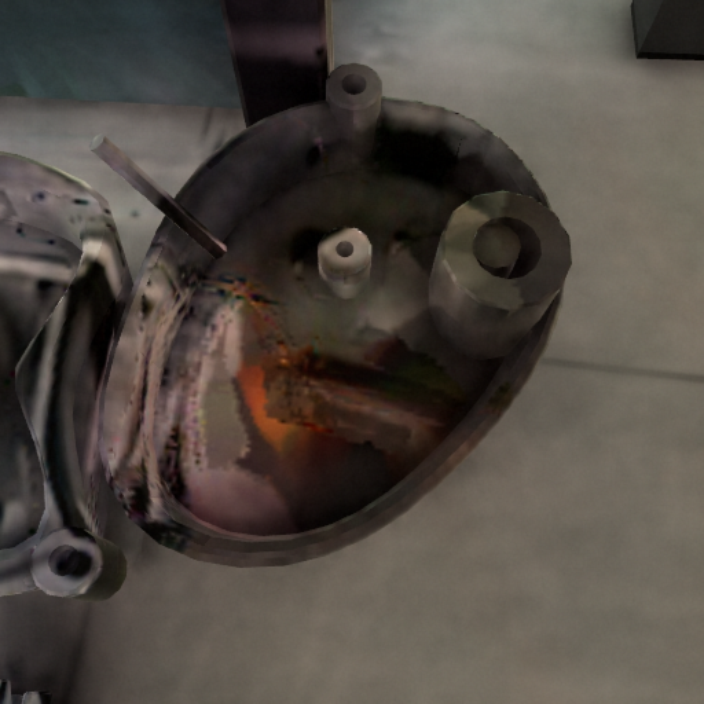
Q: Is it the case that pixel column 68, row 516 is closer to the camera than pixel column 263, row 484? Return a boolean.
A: true
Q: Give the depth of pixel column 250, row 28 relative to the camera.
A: 8.9 inches
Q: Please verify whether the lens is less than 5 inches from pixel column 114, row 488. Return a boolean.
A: false
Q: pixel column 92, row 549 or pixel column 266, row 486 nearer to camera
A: pixel column 92, row 549
